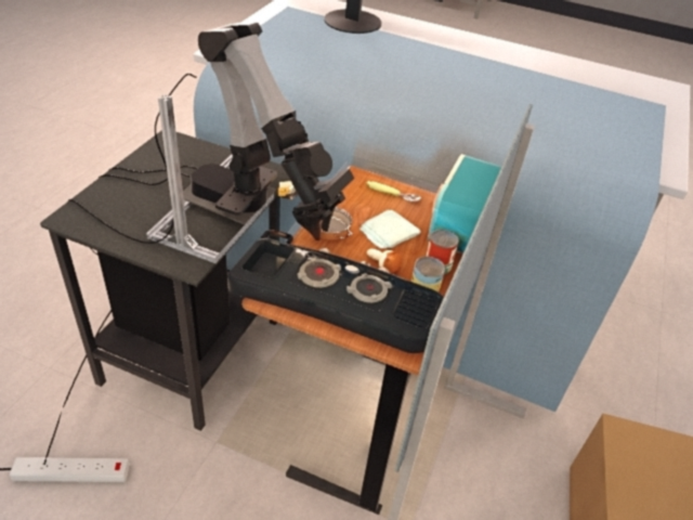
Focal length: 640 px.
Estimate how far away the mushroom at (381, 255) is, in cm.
153.6
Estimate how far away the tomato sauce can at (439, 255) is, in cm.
139.4
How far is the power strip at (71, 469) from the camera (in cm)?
167.2
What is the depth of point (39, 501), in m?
1.675
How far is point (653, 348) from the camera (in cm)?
225.8
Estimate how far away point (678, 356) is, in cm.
223.6
